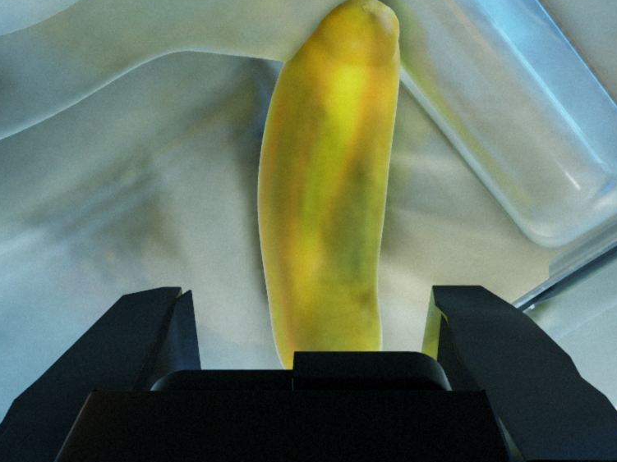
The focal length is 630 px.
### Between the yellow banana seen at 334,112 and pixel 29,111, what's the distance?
Around 56 mm.

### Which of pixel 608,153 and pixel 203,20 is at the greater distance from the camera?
Pixel 608,153.

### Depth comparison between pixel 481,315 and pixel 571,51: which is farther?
Pixel 571,51.

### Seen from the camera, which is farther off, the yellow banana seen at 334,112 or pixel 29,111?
The yellow banana seen at 334,112.

